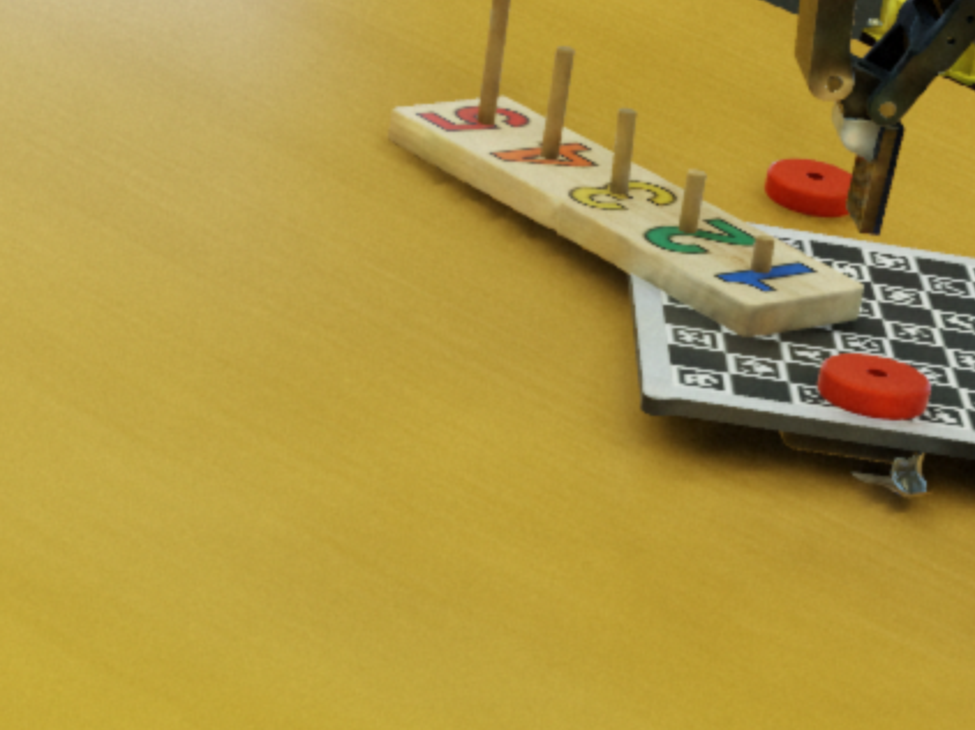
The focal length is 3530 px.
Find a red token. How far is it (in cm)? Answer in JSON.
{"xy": [853, 391], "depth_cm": 114.6}
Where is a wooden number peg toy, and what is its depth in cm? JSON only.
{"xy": [527, 153], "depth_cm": 130.8}
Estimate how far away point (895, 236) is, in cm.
135.5
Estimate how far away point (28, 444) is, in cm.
106.9
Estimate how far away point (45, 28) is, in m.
1.374
